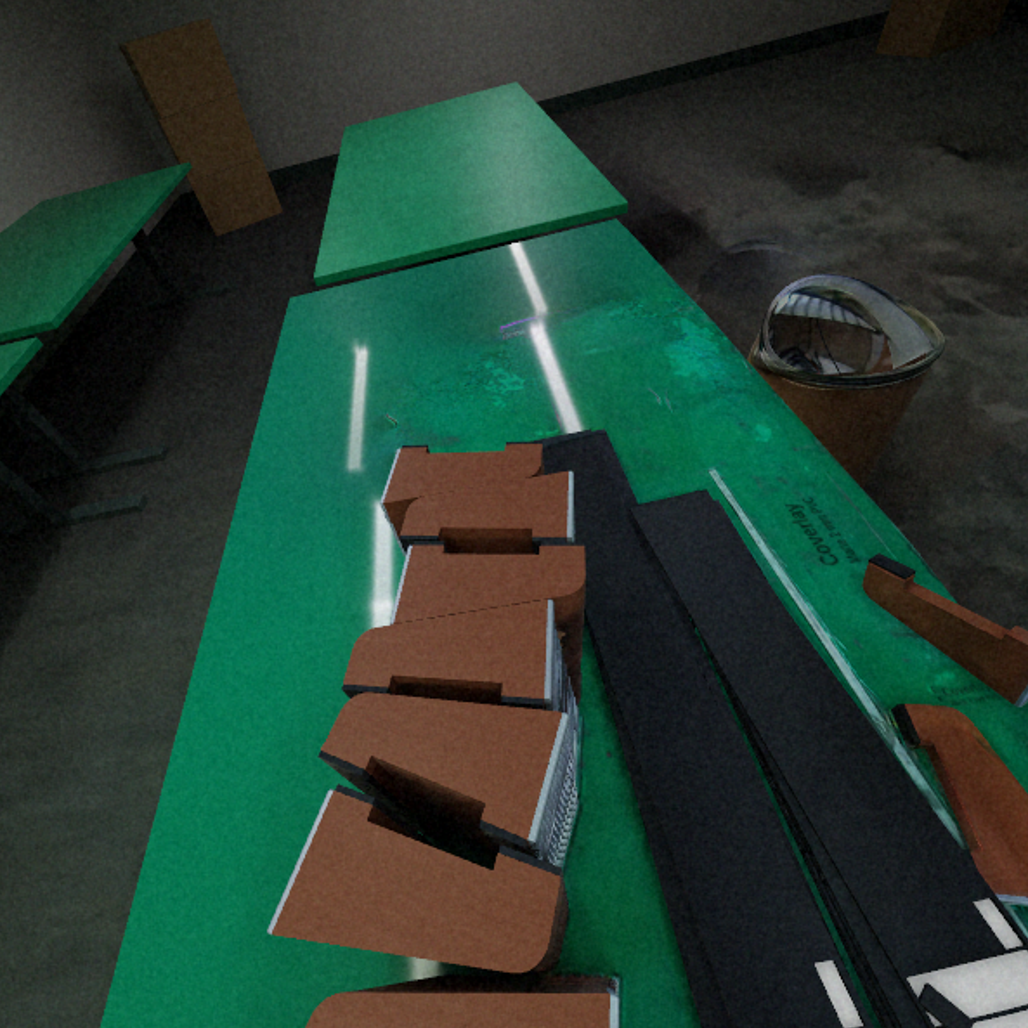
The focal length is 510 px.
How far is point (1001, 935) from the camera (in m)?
0.39
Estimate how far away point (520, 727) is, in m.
0.34
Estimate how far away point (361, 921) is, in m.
0.29
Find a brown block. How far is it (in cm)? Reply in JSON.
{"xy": [491, 761], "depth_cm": 33.3}
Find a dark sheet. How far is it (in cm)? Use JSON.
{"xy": [879, 966], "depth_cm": 38.7}
